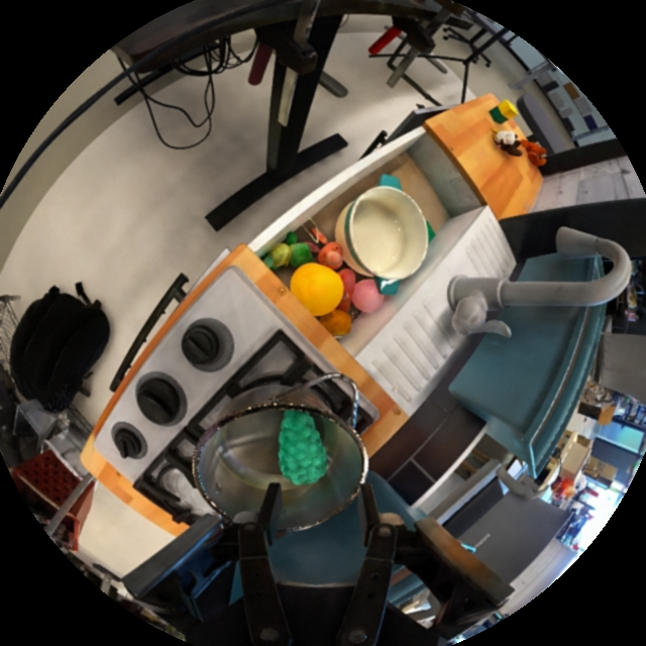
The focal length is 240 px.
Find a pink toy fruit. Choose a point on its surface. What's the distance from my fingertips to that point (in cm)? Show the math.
Where the fingertips would meet: pixel (319, 490), depth: about 12.4 cm
Pink toy fruit: pixel (369, 300), depth: about 30.0 cm
Ahead = object depth - fingertip depth = 30.0 - 12.4 = 17.6 cm
Right of the fingertips: about 6.2 cm
Down from the fingertips: about -13.4 cm
Straight-line distance = sqrt(ahead^2 + right^2 + down^2) = sqrt(17.6^2 + 6.2^2 + (-13.4)^2) = 23.0 cm
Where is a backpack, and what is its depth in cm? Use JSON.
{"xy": [67, 333], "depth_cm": 48.4}
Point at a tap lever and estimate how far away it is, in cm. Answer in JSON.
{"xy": [501, 328], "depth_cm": 17.6}
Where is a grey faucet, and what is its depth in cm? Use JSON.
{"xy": [509, 295], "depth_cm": 19.0}
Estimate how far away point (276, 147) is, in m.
0.519
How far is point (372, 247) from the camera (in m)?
0.335
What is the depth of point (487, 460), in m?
0.602
